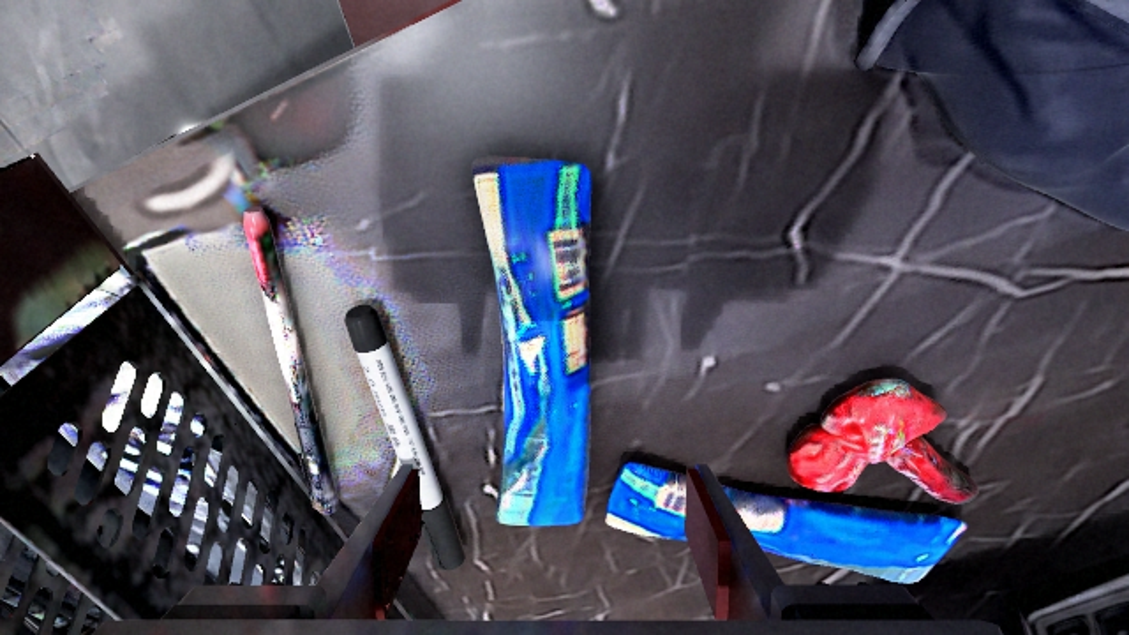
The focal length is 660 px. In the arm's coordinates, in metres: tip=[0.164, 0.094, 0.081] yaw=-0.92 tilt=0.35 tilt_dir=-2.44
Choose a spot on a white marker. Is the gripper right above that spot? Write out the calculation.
White marker: at (381, 364)
Going straight down, the gripper lands at: (553, 375)
Offset right in the picture ≈ -0.069 m
Offset up in the picture ≈ 0.001 m
Picture right, in the arm's axes = (cos(yaw), sin(yaw)) = (cos(-0.92), sin(-0.92)) = (0.606, -0.796)
Picture up, in the arm's axes = (-sin(yaw), cos(yaw)) = (0.796, 0.606)
Move = offset right * picture right + offset up * picture up = -0.069 * (0.606, -0.796) + 0.001 * (0.796, 0.606) = (-0.041, 0.056) m
Target = tip + move = (0.164, 0.094) + (-0.041, 0.056) = (0.123, 0.150) m
Distance to move = sqrt((-0.041)^2 + 0.056^2) = 0.069 m
Lined up (within 0.02 m)? 0.069 >= 0.02, so no
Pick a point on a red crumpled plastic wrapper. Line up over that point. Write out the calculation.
Red crumpled plastic wrapper: at (895, 411)
Going straight down, the gripper lands at: (553, 375)
Offset right in the picture ≈ 0.139 m
Offset up in the picture ≈ -0.022 m
Picture right, in the arm's axes = (cos(yaw), sin(yaw)) = (cos(-0.92), sin(-0.92)) = (0.606, -0.796)
Picture up, in the arm's axes = (-sin(yaw), cos(yaw)) = (0.796, 0.606)
Move = offset right * picture right + offset up * picture up = 0.139 * (0.606, -0.796) + (-0.022) * (0.796, 0.606) = (0.067, -0.124) m
Target = tip + move = (0.164, 0.094) + (0.067, -0.124) = (0.231, -0.030) m
Distance to move = sqrt(0.067^2 + (-0.124)^2) = 0.141 m
Already lined up (within 0.02 m)? 0.141 >= 0.02, so no
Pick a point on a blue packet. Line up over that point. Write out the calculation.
Blue packet: at (533, 314)
Going straight down, the gripper lands at: (553, 375)
Offset right in the picture ≈ -0.007 m
Offset up in the picture ≈ 0.027 m
Picture right, in the arm's axes = (cos(yaw), sin(yaw)) = (cos(-0.92), sin(-0.92)) = (0.606, -0.796)
Picture up, in the arm's axes = (-sin(yaw), cos(yaw)) = (0.796, 0.606)
Move = offset right * picture right + offset up * picture up = -0.007 * (0.606, -0.796) + 0.027 * (0.796, 0.606) = (0.017, 0.022) m
Target = tip + move = (0.164, 0.094) + (0.017, 0.022) = (0.181, 0.116) m
Distance to move = sqrt(0.017^2 + 0.022^2) = 0.028 m
Already lined up (within 0.02 m)? 0.028 >= 0.02, so no
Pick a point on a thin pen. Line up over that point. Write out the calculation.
Thin pen: at (290, 351)
Going straight down, the gripper lands at: (553, 375)
Offset right in the picture ≈ -0.105 m
Offset up in the picture ≈ 0.004 m
Picture right, in the arm's axes = (cos(yaw), sin(yaw)) = (cos(-0.92), sin(-0.92)) = (0.606, -0.796)
Picture up, in the arm's axes = (-sin(yaw), cos(yaw)) = (0.796, 0.606)
Move = offset right * picture right + offset up * picture up = -0.105 * (0.606, -0.796) + 0.004 * (0.796, 0.606) = (-0.060, 0.086) m
Target = tip + move = (0.164, 0.094) + (-0.060, 0.086) = (0.104, 0.180) m
Distance to move = sqrt((-0.060)^2 + 0.086^2) = 0.105 m
Already lined up (within 0.02 m)? 0.105 >= 0.02, so no
